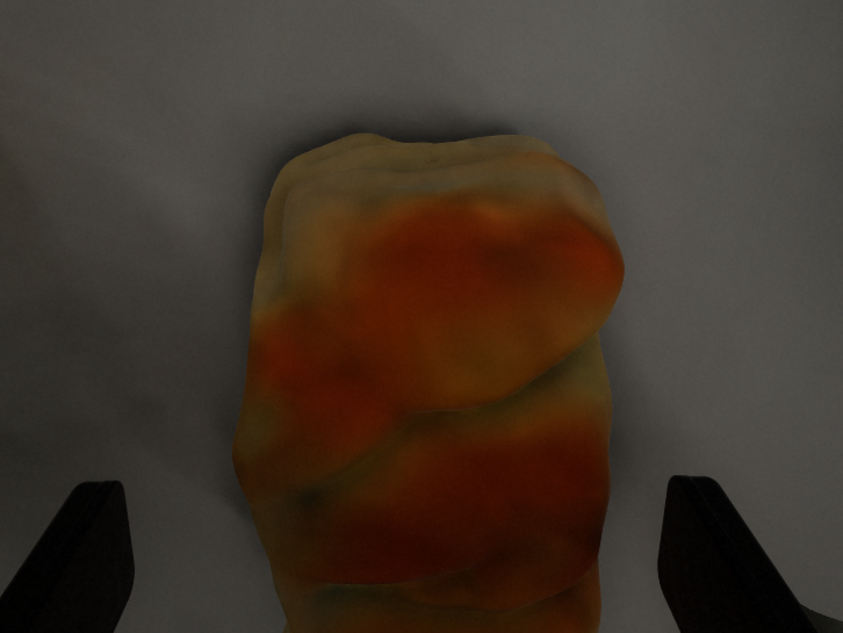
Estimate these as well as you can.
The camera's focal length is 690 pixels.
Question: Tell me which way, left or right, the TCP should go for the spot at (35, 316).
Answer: Left.

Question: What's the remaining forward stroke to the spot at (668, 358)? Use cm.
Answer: Approximately 2.2 centimetres.

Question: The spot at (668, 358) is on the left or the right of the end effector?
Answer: Right.

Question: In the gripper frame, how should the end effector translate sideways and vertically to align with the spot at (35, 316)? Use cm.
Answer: Left: 7.5 centimetres and up: 1.9 centimetres.

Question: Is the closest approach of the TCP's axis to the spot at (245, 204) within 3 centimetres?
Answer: No.

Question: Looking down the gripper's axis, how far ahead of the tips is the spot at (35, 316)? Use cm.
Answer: Approximately 2.4 centimetres.

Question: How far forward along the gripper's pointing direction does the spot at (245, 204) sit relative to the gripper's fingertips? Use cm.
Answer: Approximately 2.3 centimetres.

